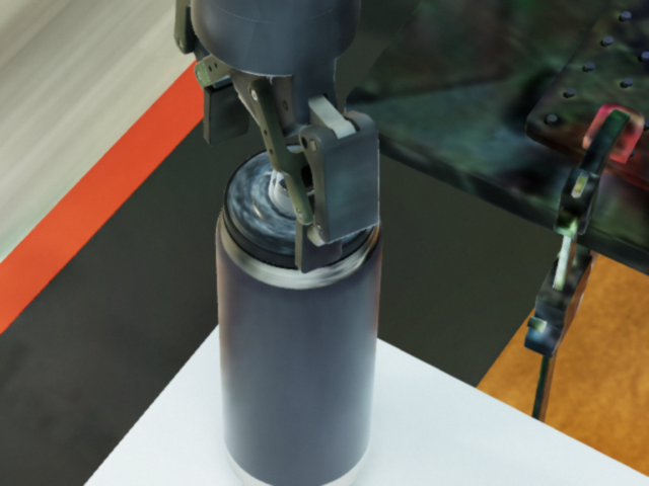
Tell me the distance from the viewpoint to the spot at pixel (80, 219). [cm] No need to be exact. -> 224 centimeters.
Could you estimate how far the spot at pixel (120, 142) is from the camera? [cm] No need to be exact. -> 232 centimeters.
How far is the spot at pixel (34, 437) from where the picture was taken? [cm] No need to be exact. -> 207 centimeters.
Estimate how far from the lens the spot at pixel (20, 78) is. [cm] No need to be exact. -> 238 centimeters.
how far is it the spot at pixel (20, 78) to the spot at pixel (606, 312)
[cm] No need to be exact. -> 73 centimeters.
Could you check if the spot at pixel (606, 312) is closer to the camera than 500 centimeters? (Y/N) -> Y.
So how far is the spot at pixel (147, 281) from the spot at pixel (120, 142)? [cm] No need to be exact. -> 20 centimeters.
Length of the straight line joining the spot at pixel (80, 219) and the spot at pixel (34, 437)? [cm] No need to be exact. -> 28 centimeters.
